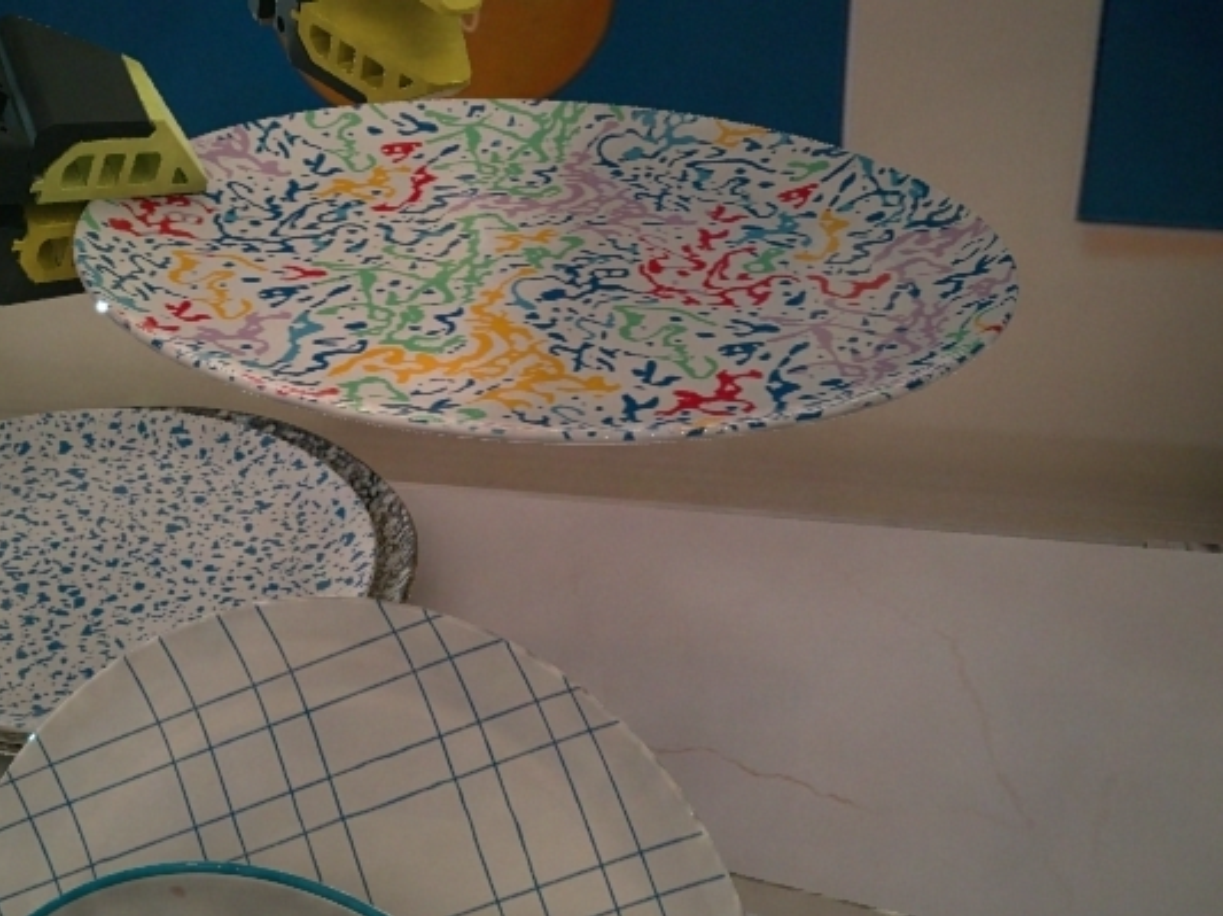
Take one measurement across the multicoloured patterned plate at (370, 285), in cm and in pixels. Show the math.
True size: about 25.2 cm
Edges: (73, 249), (1018, 294)
Apparent size = sqrt((1018 - 73)^2 + (294 - 249)^2) = 946 px
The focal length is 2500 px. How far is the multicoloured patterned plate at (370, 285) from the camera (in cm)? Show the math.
Distance from the camera = focal length * true size / apparent size = 2500 * 25.2 / 946 = 66.6 cm
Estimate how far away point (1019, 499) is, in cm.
123.2
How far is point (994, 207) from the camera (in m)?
1.156
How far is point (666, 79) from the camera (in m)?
1.149
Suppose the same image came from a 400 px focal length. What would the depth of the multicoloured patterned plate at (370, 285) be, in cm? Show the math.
Distance from the camera = focal length * true size / apparent size = 400 * 25.2 / 946 = 10.7 cm
